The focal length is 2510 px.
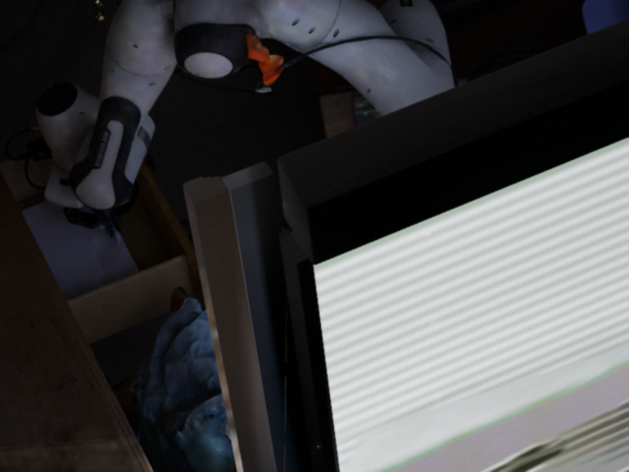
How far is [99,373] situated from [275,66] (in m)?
0.59

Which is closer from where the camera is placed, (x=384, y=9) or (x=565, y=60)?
(x=565, y=60)

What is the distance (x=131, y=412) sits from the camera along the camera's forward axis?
4.12 m

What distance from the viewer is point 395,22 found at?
12.195ft

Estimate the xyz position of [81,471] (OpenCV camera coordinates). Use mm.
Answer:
(-347, 351, 3738)

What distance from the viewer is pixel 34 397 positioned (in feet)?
12.56

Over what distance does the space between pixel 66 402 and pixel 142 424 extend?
145 millimetres

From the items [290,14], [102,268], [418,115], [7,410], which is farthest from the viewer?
[102,268]

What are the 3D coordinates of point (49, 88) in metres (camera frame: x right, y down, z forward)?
(-0.413, -0.229, 3.910)

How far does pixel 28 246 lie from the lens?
13.162ft

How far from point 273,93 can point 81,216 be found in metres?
0.38

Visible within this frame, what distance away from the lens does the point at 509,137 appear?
7.917 ft

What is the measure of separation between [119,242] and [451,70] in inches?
29.05

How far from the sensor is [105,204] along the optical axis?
386.1 centimetres

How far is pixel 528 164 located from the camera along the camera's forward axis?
2.46 m

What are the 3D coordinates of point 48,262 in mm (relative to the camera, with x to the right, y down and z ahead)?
(-443, 44, 4181)

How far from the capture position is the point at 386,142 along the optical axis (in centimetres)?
240.1

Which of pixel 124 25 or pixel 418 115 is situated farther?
pixel 124 25

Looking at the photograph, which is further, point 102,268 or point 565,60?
point 102,268

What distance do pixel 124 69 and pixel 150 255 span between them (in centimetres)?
57.8

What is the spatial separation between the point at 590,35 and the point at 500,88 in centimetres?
11.1

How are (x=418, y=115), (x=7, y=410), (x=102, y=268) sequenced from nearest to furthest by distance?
1. (x=418, y=115)
2. (x=7, y=410)
3. (x=102, y=268)

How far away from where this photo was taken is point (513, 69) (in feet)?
8.03
